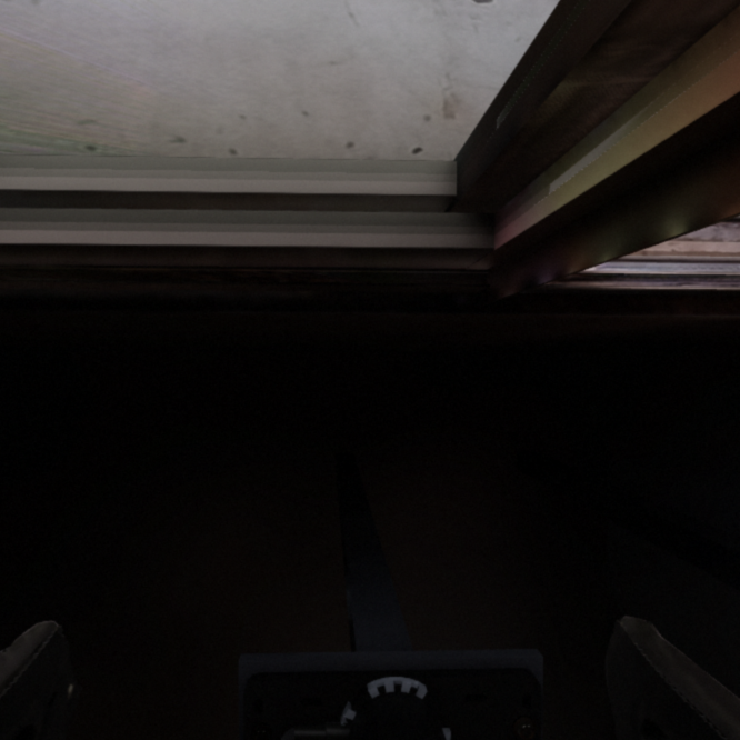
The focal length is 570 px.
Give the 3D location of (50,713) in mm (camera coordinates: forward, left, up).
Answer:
(86, 50, -54)

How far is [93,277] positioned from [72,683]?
27.4cm

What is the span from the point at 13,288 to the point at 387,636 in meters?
0.374

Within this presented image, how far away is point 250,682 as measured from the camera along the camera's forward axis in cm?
37.0

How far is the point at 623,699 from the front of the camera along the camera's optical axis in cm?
9.2

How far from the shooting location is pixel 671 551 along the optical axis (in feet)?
2.650

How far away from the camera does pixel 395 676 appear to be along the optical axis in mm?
380

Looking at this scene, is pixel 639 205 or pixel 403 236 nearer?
pixel 639 205

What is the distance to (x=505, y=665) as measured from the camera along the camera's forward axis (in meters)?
0.393

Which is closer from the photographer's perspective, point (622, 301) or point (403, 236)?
point (403, 236)

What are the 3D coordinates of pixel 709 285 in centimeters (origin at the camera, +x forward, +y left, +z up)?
(35.3, -20.5, 5.1)

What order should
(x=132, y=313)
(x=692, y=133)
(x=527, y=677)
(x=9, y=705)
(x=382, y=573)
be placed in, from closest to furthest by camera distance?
(x=9, y=705) → (x=692, y=133) → (x=132, y=313) → (x=527, y=677) → (x=382, y=573)

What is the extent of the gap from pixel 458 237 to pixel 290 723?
0.328 metres

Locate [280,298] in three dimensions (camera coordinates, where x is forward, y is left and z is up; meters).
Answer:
(0.352, 0.056, 0.045)

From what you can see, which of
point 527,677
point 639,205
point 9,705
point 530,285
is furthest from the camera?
point 527,677

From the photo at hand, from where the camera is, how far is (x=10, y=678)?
0.077 metres

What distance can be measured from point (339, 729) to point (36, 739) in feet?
1.093

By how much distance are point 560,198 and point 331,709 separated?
346 mm

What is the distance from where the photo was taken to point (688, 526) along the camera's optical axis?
2.588 ft

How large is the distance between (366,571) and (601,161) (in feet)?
1.697

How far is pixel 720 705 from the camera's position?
75mm

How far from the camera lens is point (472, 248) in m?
0.282

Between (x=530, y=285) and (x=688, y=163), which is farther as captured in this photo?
(x=530, y=285)
